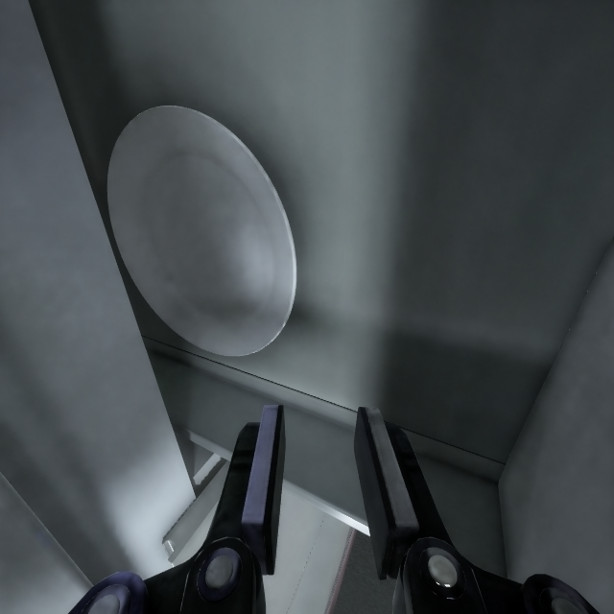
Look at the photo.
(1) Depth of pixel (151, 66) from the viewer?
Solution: Pixel (151, 66) sits about 19 centimeters away.
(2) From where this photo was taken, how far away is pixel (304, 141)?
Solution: I'd estimate 16 centimeters.
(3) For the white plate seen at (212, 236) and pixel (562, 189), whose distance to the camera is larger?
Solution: Farther: the white plate seen at (212, 236)
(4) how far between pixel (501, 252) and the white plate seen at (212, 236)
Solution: Just about 19 centimeters.
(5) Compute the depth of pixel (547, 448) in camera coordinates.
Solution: Around 14 centimeters.
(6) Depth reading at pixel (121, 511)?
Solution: 17 centimeters.
